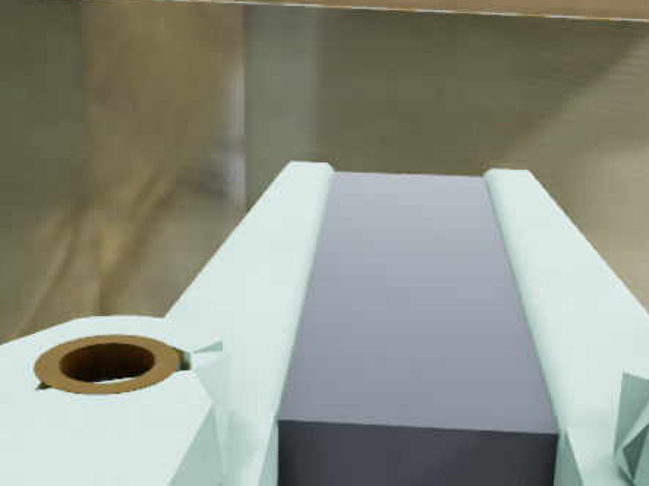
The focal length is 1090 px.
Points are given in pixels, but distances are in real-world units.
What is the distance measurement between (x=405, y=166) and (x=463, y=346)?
29.9cm

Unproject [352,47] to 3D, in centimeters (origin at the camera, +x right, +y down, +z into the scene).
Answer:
(0.9, -6.3, 35.0)

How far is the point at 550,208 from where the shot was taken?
87 millimetres

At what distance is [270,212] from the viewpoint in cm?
8.4

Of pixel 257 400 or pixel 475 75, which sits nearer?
pixel 257 400

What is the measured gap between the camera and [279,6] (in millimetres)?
352

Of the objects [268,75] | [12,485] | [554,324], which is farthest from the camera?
[268,75]

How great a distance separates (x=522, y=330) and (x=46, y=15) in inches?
13.55

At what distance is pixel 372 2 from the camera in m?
0.281

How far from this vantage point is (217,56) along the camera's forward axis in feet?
1.195

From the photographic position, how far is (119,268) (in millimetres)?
409

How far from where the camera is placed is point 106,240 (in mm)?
407

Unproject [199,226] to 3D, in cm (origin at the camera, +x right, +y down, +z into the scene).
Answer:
(-4.5, -0.6, 39.1)

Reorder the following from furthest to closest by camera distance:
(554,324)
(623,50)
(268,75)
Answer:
(268,75) → (623,50) → (554,324)

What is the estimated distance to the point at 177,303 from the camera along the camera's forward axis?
6.6 centimetres

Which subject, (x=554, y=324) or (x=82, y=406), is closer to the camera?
(x=82, y=406)

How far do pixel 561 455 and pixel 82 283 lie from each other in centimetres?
38.2

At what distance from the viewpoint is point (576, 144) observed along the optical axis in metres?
0.339

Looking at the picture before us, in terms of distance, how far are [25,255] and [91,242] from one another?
0.031m

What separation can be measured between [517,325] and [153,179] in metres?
0.334

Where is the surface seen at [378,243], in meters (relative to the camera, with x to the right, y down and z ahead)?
(0.004, 0.000, 0.080)

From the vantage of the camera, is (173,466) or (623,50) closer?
(173,466)

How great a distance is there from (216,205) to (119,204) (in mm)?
39
